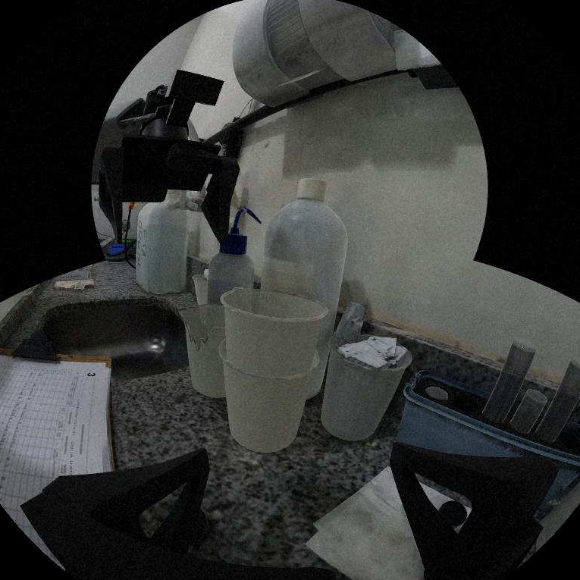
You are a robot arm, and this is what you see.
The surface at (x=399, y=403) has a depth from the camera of 241 mm.
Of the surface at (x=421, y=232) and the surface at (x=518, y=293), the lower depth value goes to the surface at (x=518, y=293).
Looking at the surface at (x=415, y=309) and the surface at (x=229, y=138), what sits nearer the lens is the surface at (x=415, y=309).
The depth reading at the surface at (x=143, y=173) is 205 mm.
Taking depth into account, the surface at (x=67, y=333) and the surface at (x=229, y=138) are 615 mm apart.
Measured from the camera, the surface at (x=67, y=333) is 433 mm away.
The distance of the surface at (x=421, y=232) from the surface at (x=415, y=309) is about 86 mm.
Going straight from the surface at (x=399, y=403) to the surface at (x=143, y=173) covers 372 mm.
